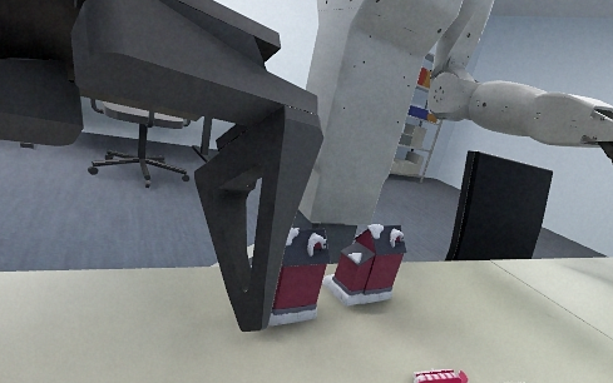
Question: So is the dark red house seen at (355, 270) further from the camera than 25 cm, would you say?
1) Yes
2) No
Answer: 1

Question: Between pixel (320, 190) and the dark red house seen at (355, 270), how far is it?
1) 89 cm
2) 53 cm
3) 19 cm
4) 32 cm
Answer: 4

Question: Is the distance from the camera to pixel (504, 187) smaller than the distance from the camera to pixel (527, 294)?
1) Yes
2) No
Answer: 2

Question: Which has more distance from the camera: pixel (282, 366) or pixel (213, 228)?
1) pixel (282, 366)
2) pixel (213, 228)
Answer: 1

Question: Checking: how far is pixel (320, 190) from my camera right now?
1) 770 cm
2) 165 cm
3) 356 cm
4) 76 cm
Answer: 4

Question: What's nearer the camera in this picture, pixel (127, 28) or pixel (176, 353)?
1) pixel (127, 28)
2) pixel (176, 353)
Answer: 1

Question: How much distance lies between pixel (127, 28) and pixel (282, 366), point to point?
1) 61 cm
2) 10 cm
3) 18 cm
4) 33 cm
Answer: 4

